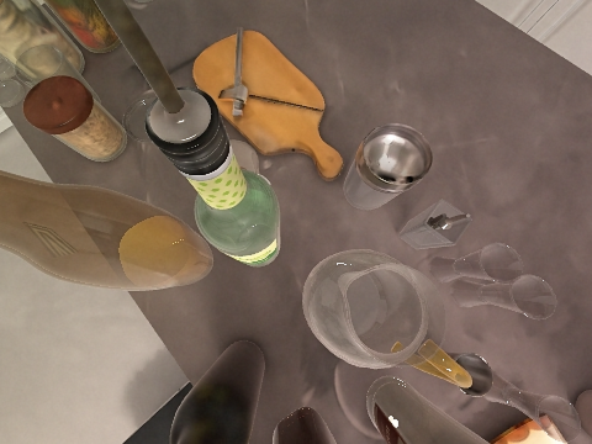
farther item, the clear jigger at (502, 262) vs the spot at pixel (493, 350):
The spot at pixel (493, 350).
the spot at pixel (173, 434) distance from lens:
16.9 cm.
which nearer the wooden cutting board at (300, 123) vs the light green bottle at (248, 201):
The light green bottle.
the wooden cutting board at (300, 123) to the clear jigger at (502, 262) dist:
35.3 cm.
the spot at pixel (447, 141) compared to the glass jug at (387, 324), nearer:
The glass jug at (387, 324).
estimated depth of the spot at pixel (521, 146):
46.4 cm.
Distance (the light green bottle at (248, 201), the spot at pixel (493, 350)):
42.7 cm.
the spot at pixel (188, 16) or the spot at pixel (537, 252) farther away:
The spot at pixel (188, 16).
